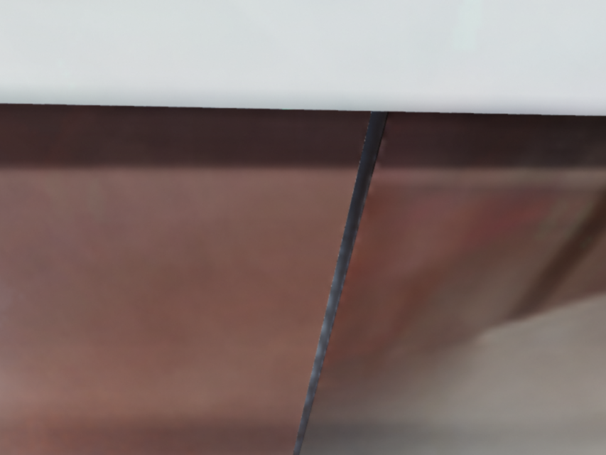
| true distance pixel (551, 200) to pixel (525, 52) | 8 centimeters. |
| pixel (329, 217) minus pixel (525, 52) depth | 7 centimeters. |
| viewer distance to pixel (498, 13) | 9 centimeters. |
| lens-to-pixel (214, 225) distance | 17 centimeters. |
| depth of pixel (551, 200) | 17 centimeters. |
| spatial distance pixel (470, 298) to pixel (498, 13) | 14 centimeters. |
| pixel (246, 296) depth value | 21 centimeters. |
| spatial distance pixel (329, 217) to pixel (214, 225) | 4 centimeters. |
